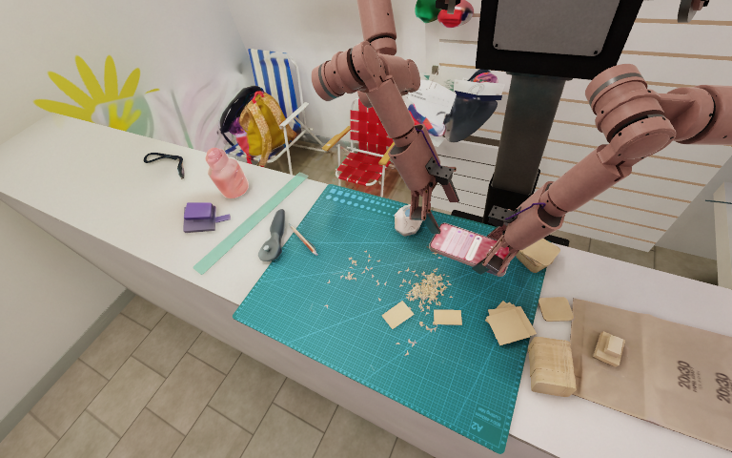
**Question:** is the camera less than 1 m away from the small tan card at x=443, y=316
Return JSON.
**Answer:** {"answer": true}

**Question:** How far is the teal cutting mat at x=482, y=374 from where the picture was taken? [m] Return JSON.
**Answer:** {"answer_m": 0.641}

**Question:** how far away is the red folding chair at x=376, y=140 from the camera in this shot
[m] Return JSON.
**Answer:** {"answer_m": 2.339}

